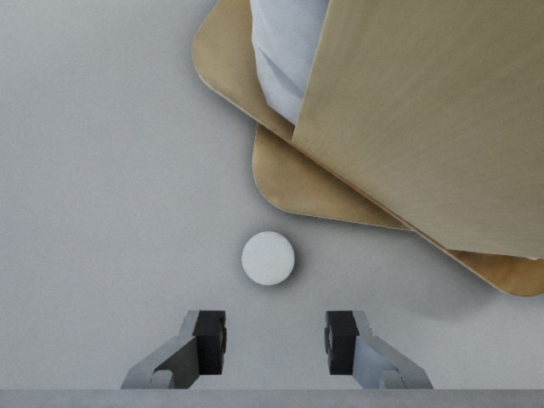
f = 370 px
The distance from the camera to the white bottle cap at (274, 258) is 7.9 in.
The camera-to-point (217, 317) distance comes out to 5.5 in.
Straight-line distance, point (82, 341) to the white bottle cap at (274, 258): 4.6 in.
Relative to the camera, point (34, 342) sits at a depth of 8.2 in.
